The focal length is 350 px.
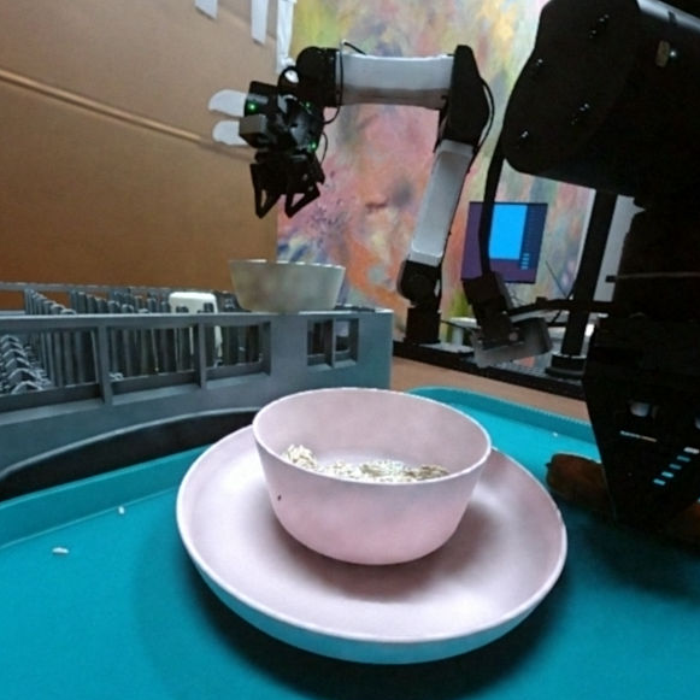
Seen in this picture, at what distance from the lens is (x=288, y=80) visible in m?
0.960

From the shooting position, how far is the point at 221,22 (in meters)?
0.821

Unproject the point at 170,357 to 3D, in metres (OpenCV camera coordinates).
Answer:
(-0.138, 0.006, 0.265)

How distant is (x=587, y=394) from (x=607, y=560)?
0.264ft

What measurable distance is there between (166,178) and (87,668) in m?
0.911

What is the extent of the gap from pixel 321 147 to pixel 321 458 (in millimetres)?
1083

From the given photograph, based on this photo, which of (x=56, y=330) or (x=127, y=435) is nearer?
(x=56, y=330)

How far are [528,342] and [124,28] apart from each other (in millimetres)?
987

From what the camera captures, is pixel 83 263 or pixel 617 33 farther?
pixel 83 263

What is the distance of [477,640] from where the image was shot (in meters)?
0.103

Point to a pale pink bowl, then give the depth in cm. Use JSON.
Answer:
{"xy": [313, 511], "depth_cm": 13.6}

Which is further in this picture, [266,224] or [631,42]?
[266,224]

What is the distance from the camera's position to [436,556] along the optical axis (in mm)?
156

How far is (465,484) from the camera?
14.0 centimetres

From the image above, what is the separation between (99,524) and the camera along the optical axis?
0.545ft

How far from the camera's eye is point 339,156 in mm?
1113

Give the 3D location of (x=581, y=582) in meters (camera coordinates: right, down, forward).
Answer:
(0.100, 0.101, 0.150)

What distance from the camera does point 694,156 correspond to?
131mm
